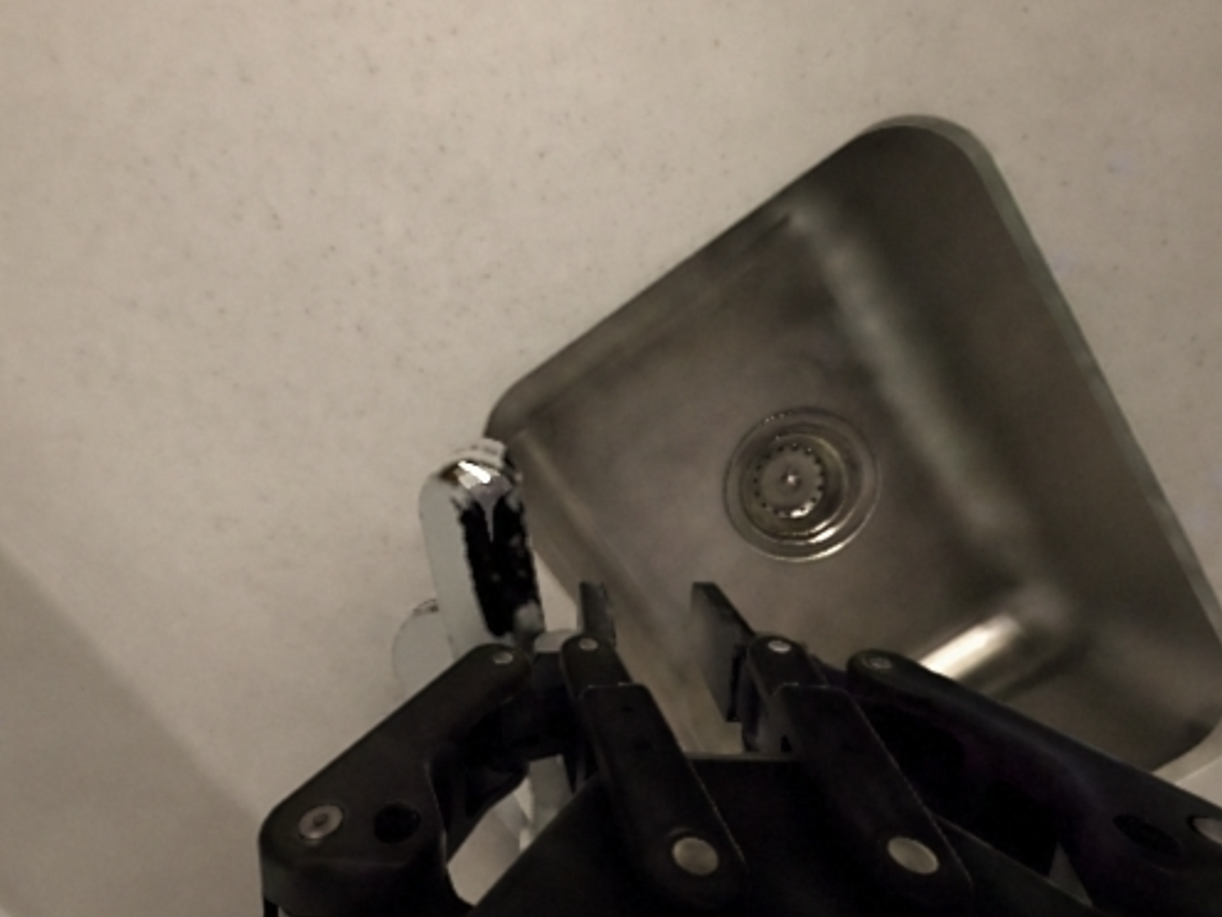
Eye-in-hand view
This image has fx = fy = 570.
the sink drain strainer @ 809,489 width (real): 8 cm.
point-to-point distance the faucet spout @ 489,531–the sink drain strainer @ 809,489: 39 cm.
